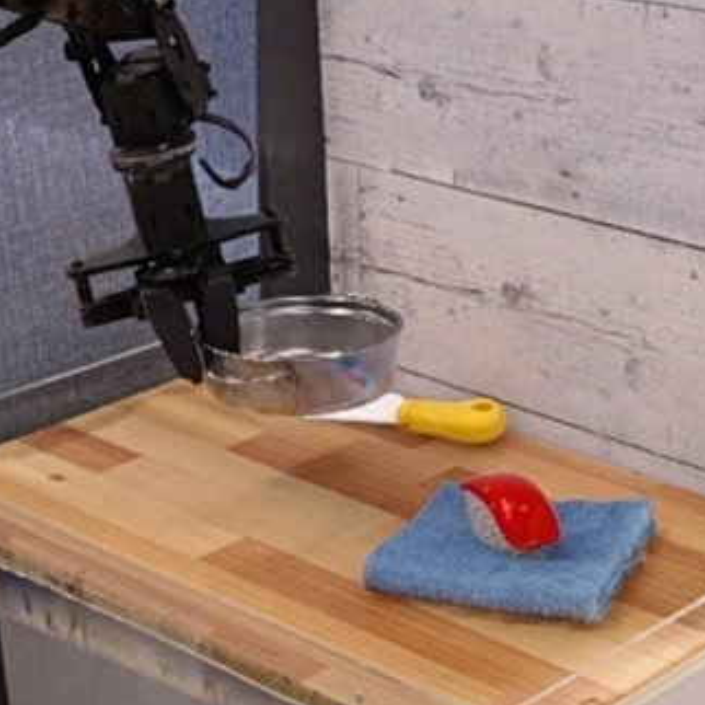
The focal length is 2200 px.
Please report the distance between the lens and the silver metal pot at (281, 373). Measure in m. A rough figure will do. Use a full sentence.
The camera's distance to the silver metal pot at (281, 373) comes out to 0.96 meters.

Along the viewing direction, how far away is the towel at (443, 544) (m)? A rough figure will do. Use a full sentence.
Seen from the camera, the towel at (443, 544) lies at a depth of 0.95 meters.

Determine whether pixel (697, 329) is positioned farther from the camera than pixel (347, 235).
no

How far away does the toy knife at (474, 428) sit from the point where this was shot (m)? A rough figure will do. Use a full sentence.
Measured from the camera, the toy knife at (474, 428) is 1.07 meters away.

Estimate how far from the lens pixel (671, 401) is. Measure in m. A rough figure will do. Use a full sentence.
Pixel (671, 401) lies at roughly 1.01 meters from the camera.

